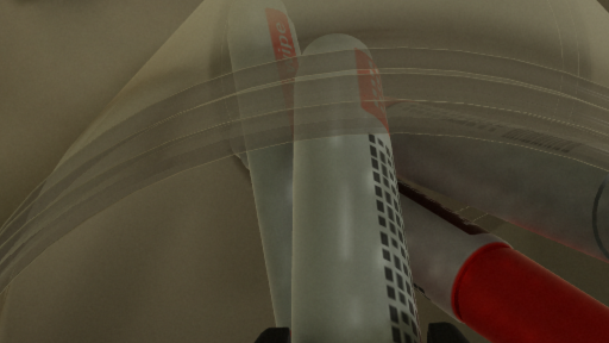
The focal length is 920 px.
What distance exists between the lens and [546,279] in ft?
0.524

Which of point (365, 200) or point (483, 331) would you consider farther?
point (483, 331)

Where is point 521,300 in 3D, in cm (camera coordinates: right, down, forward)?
(3.7, 2.2, 15.8)

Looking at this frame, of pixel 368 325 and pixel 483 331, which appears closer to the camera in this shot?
pixel 368 325

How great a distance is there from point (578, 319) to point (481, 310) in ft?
0.067

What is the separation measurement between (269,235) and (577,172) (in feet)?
0.234

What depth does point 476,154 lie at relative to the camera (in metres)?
0.160

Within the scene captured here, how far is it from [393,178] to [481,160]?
21mm

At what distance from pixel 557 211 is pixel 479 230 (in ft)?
0.133

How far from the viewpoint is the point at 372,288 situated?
0.118m

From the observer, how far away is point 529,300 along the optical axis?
0.156 meters

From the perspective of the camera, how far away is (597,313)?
0.488 ft

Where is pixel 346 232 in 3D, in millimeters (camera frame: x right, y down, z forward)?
(6, 8, 127)

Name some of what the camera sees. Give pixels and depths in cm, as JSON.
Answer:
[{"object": "red cap", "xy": [521, 305], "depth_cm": 15.7}]

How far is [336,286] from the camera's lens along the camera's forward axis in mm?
119

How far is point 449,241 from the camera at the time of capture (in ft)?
0.571

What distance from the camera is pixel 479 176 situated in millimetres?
158
